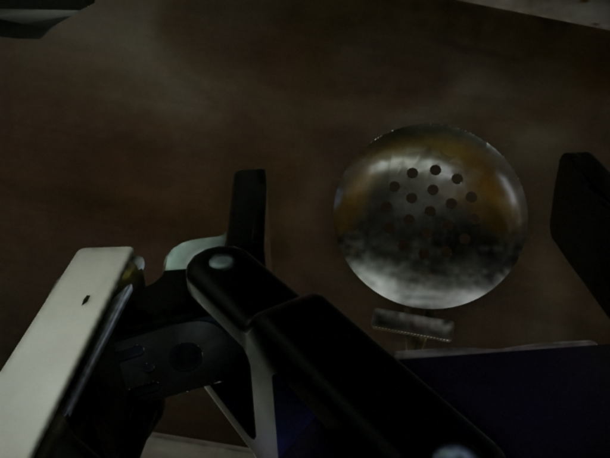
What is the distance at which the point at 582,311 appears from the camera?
0.746 feet

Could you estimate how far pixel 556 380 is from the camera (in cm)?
9.5

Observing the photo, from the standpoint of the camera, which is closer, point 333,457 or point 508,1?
point 333,457

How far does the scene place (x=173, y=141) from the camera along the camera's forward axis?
0.223 meters

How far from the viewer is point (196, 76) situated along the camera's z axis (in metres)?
0.224

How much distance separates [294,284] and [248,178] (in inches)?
2.99

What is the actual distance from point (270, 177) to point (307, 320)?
0.428ft

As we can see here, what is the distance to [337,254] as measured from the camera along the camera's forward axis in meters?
0.224

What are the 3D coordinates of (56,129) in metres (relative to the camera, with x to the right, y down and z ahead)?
(-0.077, -0.031, 0.221)

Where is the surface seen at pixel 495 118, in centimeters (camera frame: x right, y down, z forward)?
(6.1, -3.5, 22.8)

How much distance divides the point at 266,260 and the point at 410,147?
48 mm

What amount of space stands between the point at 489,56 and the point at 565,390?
0.157 metres

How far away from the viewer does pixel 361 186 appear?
0.168m

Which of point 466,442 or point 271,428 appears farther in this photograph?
point 271,428

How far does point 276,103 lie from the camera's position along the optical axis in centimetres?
22.4

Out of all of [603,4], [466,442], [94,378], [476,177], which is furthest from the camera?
[603,4]

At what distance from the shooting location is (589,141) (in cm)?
22.9
